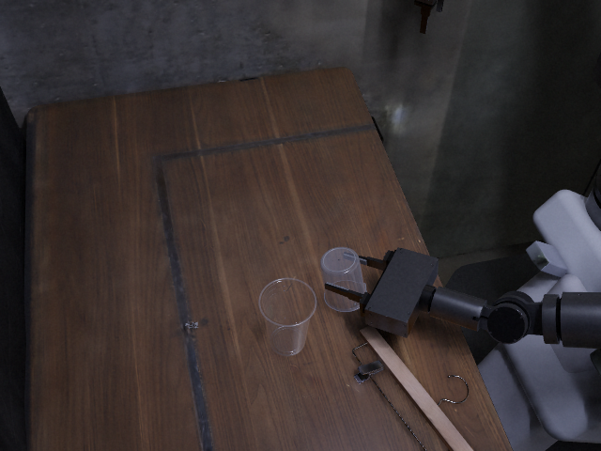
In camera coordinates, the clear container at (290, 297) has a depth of 4.0 feet.
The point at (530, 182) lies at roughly 7.4 feet from the camera.
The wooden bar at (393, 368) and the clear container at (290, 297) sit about 0.7 feet from each other.
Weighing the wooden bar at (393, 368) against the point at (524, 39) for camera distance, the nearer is the wooden bar at (393, 368).
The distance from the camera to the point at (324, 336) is 4.1 feet.
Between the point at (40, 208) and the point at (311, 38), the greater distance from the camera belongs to the point at (311, 38).
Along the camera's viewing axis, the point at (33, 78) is 5.2 feet out.
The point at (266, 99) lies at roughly 5.4 feet from the camera.
